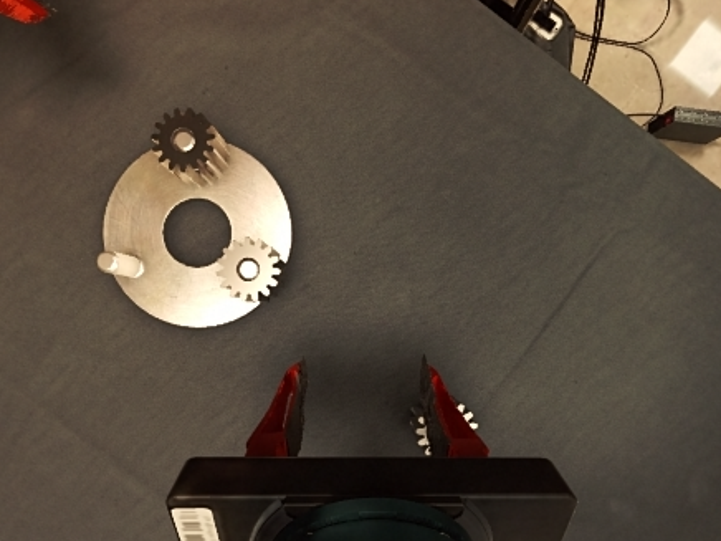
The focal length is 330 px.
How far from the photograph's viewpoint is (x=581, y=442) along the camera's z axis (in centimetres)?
23.7

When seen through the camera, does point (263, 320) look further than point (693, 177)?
No

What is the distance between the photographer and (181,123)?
225mm

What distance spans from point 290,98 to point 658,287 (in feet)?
1.019

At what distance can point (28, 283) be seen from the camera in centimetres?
23.8

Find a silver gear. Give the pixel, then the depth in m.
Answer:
(267, 285), 0.213 m

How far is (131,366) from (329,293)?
16.0 centimetres

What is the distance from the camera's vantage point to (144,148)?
25.6 centimetres

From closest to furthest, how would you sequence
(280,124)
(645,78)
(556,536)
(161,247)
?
(556,536), (161,247), (280,124), (645,78)

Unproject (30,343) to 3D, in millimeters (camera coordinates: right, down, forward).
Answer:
(-252, 59, 232)

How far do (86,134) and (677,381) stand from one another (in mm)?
481

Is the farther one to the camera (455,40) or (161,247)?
(455,40)

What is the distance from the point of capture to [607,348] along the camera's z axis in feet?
0.815

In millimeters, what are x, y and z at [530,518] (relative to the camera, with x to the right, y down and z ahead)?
(45, 68, 80)

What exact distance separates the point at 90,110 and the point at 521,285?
35.0 centimetres

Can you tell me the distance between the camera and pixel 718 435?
0.242 meters

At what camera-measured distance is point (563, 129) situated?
0.889 ft

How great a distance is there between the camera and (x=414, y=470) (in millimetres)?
84
